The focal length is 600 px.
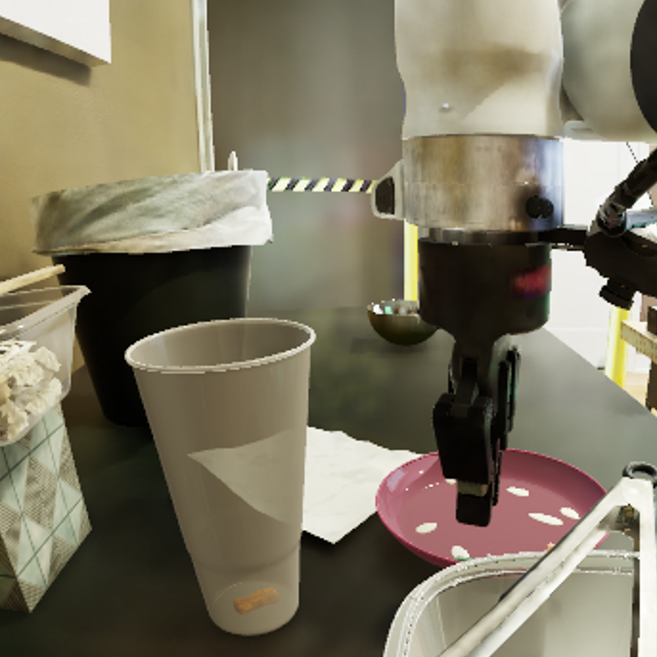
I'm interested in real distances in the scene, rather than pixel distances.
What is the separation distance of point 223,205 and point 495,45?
15.21 inches

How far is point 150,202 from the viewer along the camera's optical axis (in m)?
0.556

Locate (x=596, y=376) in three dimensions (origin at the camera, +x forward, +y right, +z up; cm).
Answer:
(77.7, 37.1, -5.6)

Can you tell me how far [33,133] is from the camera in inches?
31.14

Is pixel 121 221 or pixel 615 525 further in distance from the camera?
pixel 121 221

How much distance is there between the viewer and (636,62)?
243mm

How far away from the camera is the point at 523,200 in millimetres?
279

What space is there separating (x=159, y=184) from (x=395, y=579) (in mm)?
412

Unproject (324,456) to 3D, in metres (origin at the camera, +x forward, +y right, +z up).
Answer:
(0.564, -0.004, -0.122)

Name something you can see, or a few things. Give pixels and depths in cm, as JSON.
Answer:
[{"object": "tall frosted cup", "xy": [236, 458], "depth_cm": 27.9}, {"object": "small metal bowl", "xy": [391, 324], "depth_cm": 90.1}]

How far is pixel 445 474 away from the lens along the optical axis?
323 mm

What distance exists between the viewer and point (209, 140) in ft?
6.254

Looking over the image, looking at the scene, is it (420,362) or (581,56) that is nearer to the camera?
(581,56)

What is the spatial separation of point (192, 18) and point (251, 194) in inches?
57.06

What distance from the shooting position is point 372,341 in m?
0.980

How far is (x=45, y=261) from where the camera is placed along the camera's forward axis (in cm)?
83.0

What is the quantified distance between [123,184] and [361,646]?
45.3 centimetres
